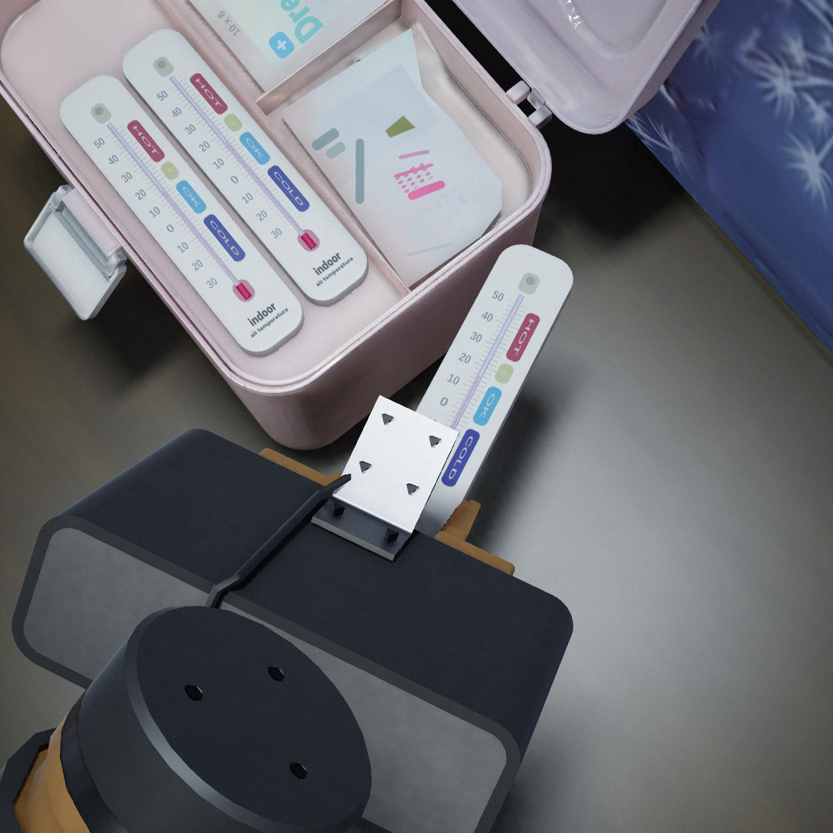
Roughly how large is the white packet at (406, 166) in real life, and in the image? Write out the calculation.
True span: about 9.4 cm
Edges: (344, 70), (461, 250)
Apparent span = sqrt((461 - 344)^2 + (250 - 70)^2) = 215 px
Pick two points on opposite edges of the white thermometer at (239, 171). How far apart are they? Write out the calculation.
True span: about 3.2 cm
Edges: (216, 191), (274, 143)
Apparent span = sqrt((274 - 216)^2 + (191 - 143)^2) = 75 px
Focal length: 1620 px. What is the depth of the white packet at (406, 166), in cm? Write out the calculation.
Distance from the camera = focal length * true span / apparent span = 1620 * 9.4 / 215 = 70.8 cm
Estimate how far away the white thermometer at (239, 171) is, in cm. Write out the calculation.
Distance from the camera = focal length * true span / apparent span = 1620 * 3.2 / 75 = 69.1 cm
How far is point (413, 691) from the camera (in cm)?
42.3
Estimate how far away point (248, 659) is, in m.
0.291
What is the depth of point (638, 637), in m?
0.743
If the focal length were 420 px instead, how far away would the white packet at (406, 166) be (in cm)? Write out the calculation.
Distance from the camera = focal length * true span / apparent span = 420 * 9.4 / 215 = 18.4 cm
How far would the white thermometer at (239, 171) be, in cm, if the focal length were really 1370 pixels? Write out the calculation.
Distance from the camera = focal length * true span / apparent span = 1370 * 3.2 / 75 = 58.5 cm
